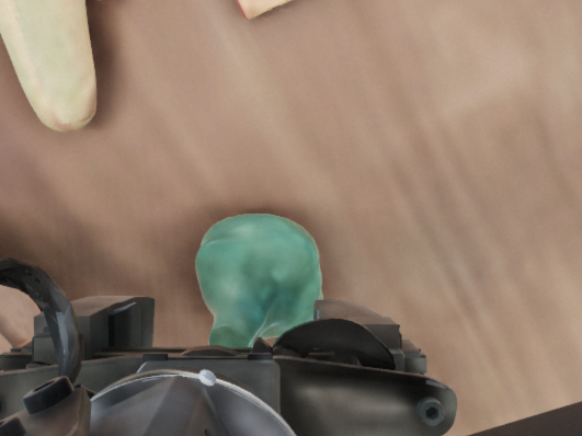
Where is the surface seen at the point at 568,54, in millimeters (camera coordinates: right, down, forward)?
(96, -56, 225)

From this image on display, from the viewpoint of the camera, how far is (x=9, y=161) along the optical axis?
22.5cm

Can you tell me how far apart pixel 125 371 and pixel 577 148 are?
18.2 centimetres

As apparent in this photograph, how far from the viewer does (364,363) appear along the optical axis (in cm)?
14.5

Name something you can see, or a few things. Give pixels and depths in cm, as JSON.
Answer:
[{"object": "toy vegetable", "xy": [26, 8], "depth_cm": 18.1}]

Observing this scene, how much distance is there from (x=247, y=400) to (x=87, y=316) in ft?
0.244

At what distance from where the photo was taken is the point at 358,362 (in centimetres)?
14.9

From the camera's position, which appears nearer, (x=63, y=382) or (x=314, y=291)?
(x=63, y=382)

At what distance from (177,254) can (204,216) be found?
1.9 centimetres

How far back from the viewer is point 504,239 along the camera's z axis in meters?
0.250

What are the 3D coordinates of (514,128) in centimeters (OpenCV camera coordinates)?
(8.0, -3.2, 23.4)

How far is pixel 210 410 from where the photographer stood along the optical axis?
85 mm

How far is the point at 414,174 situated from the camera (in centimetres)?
23.8

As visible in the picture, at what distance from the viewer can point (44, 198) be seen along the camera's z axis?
0.231 meters

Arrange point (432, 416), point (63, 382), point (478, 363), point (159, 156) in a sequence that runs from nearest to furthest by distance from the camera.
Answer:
point (63, 382)
point (432, 416)
point (159, 156)
point (478, 363)

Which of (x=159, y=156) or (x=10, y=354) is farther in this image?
(x=159, y=156)

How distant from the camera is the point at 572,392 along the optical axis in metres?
0.280
